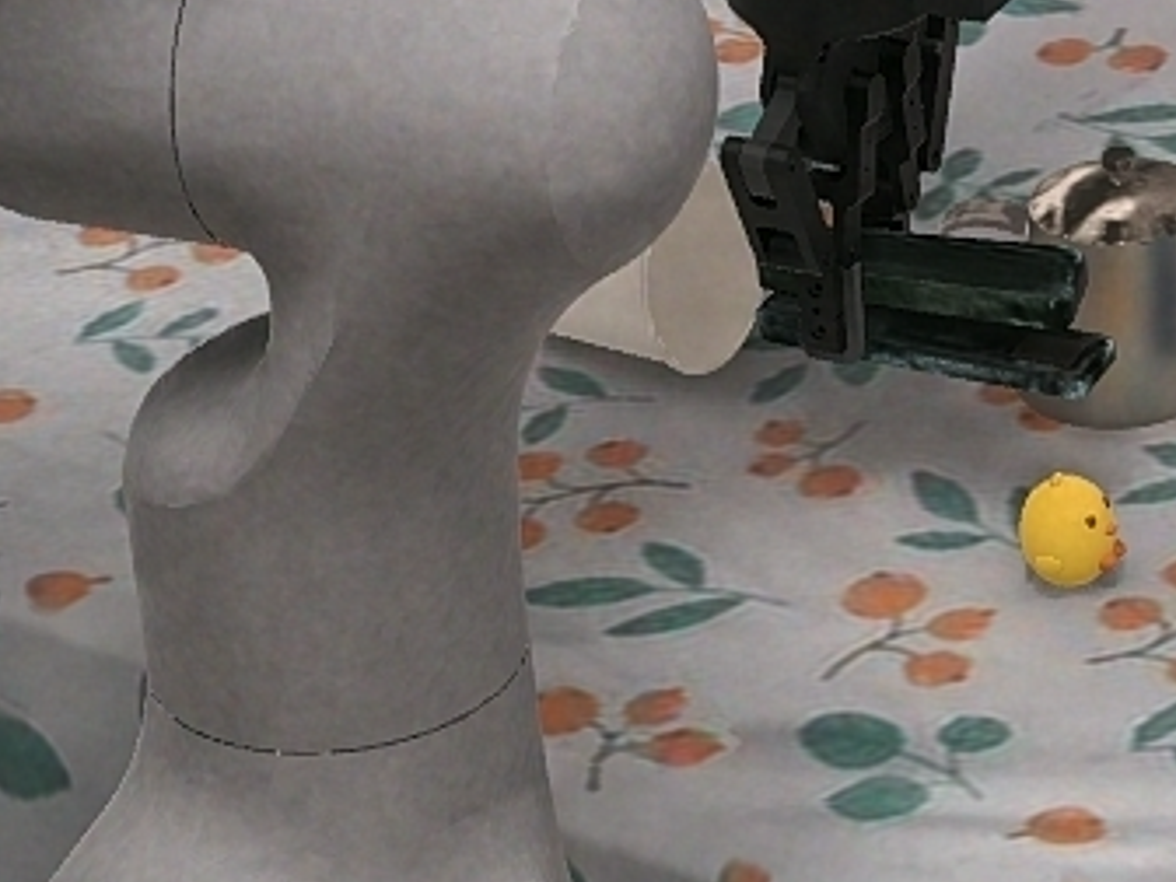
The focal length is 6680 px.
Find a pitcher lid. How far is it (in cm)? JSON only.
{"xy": [1163, 190], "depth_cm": 232.9}
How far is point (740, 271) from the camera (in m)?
2.411
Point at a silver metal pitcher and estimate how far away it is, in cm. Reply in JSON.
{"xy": [1149, 299], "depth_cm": 231.9}
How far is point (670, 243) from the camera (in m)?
2.423
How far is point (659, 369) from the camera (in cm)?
239.0
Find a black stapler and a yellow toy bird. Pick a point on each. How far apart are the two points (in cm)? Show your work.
Black stapler: at (915, 316), depth ≈ 226.6 cm
Yellow toy bird: at (1051, 537), depth ≈ 222.6 cm
Difference across the image ≈ 8.7 cm
Depth difference = 226.6 - 222.6 = 4.0 cm
Straight-line distance = √(difference across the image² + depth difference²) = √(8.7² + 4.0²) = 9.6 cm
